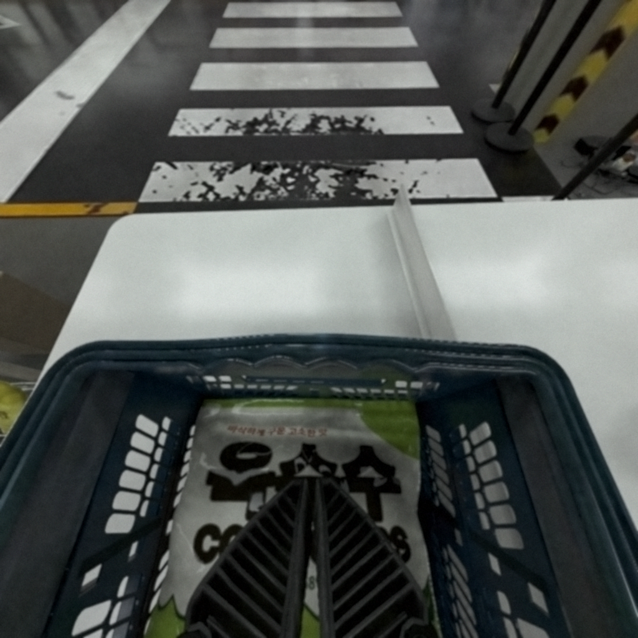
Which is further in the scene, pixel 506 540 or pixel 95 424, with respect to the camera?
pixel 506 540

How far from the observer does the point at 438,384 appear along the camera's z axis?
13.3cm

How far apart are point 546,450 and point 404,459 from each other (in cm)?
8.5

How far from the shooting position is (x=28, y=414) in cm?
8.4

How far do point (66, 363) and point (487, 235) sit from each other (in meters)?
0.45

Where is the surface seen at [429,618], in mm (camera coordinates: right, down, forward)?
(55, 149, 116)

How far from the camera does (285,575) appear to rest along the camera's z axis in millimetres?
67

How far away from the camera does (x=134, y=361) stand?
96 mm

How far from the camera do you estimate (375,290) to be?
0.30m

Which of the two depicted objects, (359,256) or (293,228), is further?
(293,228)

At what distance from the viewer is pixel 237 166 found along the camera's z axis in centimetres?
162.0

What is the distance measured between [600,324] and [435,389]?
0.974 ft

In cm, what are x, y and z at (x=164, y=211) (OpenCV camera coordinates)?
(-94.3, -65.5, 142.5)

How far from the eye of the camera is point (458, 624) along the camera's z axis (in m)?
0.14

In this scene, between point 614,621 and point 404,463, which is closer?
point 614,621

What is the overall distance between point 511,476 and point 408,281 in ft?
0.76

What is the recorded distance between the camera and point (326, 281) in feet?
1.00
